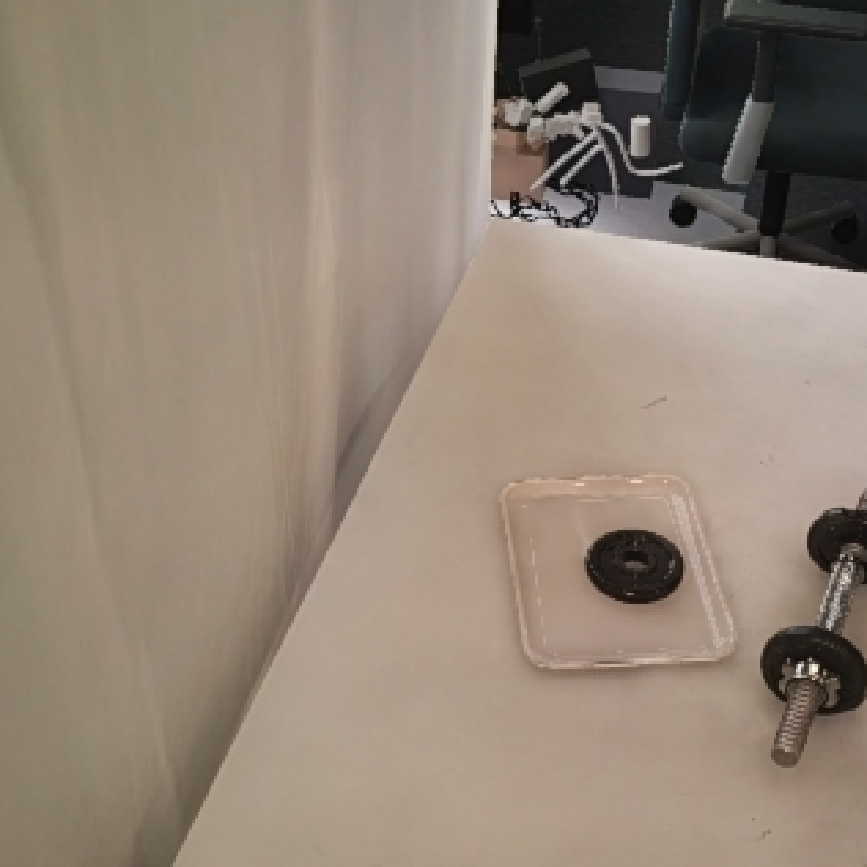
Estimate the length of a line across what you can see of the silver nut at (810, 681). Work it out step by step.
Physical span ≈ 4.6 cm
Edges: (785, 676), (839, 687)
Apparent span = √((839 - 785)² + (687 - 676)²) = 55 px
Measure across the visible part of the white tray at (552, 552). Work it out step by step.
Physical span ≈ 19.3 cm
Edges: (513, 578), (713, 562)
Apparent span = √((713 - 513)² + (578 - 562)²) = 201 px
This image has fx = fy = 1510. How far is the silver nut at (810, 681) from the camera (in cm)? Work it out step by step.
Depth = focal length × physical span / apparent span = 1510 × 4.6 / 55 = 126.3 cm
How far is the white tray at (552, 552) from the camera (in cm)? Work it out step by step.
Depth = focal length × physical span / apparent span = 1510 × 19.3 / 201 = 145.0 cm
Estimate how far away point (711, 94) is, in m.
2.87
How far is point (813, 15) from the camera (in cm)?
257.8
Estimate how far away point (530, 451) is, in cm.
158.9
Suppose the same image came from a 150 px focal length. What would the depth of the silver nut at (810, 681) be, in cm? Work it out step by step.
Depth = focal length × physical span / apparent span = 150 × 4.6 / 55 = 12.5 cm
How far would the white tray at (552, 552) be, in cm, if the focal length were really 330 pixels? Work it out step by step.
Depth = focal length × physical span / apparent span = 330 × 19.3 / 201 = 31.7 cm
